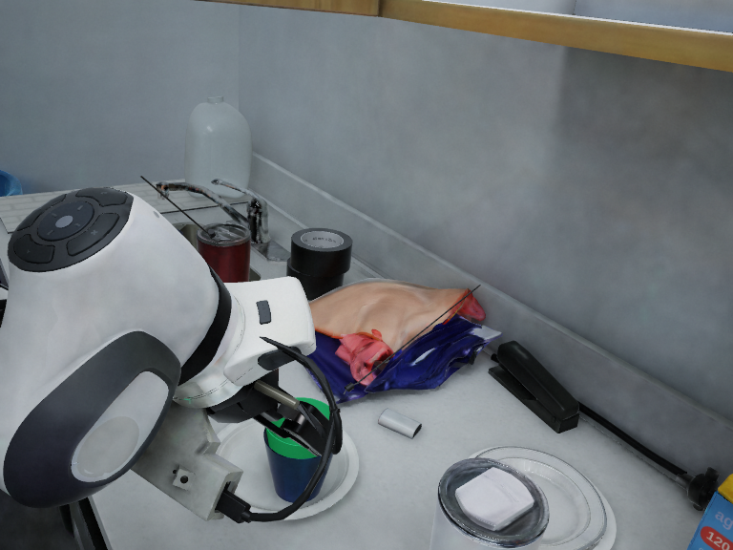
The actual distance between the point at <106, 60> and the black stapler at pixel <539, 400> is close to 1.79 metres.
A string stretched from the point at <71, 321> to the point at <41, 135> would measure 1.90 metres.
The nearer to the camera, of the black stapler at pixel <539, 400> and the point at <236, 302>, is the point at <236, 302>.
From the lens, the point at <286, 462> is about 0.61 metres away.
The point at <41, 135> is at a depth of 1.92 metres.
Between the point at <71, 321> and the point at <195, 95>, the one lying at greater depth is the point at <195, 95>.
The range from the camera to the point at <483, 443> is 0.77 metres.
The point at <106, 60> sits 1.94 metres from the camera.
